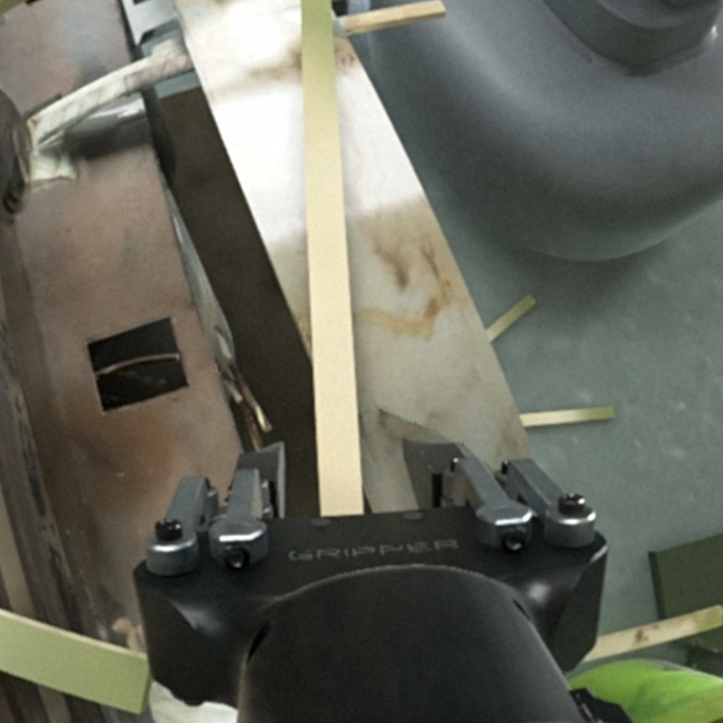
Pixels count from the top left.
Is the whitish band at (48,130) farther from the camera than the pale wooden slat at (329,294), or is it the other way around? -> the whitish band
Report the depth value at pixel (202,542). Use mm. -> Pixel (202,542) sits about 130 millimeters away.
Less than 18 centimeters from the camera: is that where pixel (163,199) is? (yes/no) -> No.
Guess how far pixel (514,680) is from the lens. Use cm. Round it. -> Roughly 7 centimeters.
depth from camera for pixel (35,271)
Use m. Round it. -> The depth is 0.29 meters.
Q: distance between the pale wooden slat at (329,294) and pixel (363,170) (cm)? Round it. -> About 6 centimeters, straight-line.
